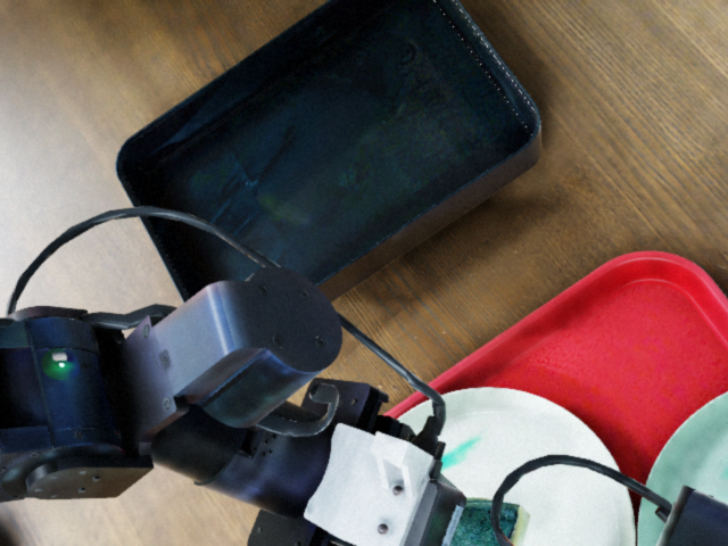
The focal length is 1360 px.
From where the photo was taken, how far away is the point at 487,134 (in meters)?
0.922

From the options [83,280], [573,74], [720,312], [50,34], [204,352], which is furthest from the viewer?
[50,34]

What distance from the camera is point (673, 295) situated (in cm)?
85.2

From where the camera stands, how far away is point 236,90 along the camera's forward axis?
0.979 meters

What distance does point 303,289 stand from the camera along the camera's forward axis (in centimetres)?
64.6

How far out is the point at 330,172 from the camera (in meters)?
0.951

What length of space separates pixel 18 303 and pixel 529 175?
38.8 cm

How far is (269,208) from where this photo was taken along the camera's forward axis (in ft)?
3.139

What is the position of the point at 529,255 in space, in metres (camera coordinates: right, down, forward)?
(0.109, -0.012, 0.895)

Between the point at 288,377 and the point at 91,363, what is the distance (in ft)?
0.306

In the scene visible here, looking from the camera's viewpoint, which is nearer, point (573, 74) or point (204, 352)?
point (204, 352)

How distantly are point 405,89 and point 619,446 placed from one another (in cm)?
29.3

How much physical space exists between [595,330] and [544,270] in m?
0.055

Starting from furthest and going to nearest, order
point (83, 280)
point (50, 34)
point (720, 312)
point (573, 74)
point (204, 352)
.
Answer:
point (50, 34) → point (83, 280) → point (573, 74) → point (720, 312) → point (204, 352)

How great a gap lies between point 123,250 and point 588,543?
401 millimetres

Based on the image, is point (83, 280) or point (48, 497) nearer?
point (48, 497)

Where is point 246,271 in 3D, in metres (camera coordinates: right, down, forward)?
(-0.082, -0.001, 0.946)

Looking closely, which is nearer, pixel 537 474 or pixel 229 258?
pixel 537 474

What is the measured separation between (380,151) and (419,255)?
3.15 inches

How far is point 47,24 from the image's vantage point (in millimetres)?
1091

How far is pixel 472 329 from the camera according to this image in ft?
2.921

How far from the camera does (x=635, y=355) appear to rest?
0.847 meters

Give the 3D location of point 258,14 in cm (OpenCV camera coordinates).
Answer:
(-7.9, -19.5, 102.9)
